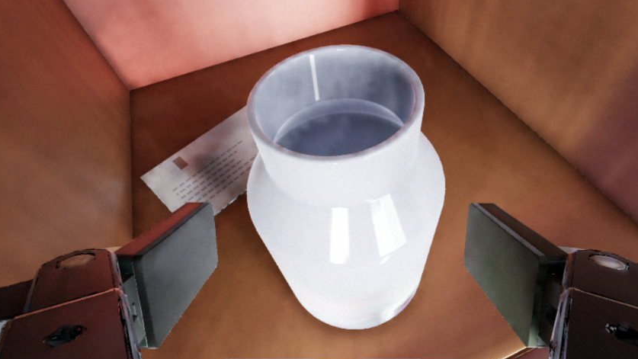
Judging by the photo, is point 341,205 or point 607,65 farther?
point 607,65

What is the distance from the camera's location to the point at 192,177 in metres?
0.293

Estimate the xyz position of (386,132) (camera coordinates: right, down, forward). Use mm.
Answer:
(36, -25, 173)

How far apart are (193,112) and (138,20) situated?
0.101 meters

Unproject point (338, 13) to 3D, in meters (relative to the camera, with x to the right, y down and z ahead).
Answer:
(0.024, -0.199, 0.399)

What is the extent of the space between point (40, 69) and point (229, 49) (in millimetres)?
192

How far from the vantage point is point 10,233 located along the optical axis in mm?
159

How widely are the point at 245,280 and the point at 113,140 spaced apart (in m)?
0.176

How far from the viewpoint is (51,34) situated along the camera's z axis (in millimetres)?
265

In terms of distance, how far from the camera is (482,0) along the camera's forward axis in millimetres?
280

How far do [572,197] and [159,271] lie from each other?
0.271 meters

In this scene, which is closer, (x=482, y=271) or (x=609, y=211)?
(x=482, y=271)

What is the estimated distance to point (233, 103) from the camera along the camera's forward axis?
0.349 metres

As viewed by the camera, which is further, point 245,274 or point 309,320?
point 245,274

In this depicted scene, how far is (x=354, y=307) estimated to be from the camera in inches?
6.24

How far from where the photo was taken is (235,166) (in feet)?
0.963

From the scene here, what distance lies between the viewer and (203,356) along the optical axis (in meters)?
0.206
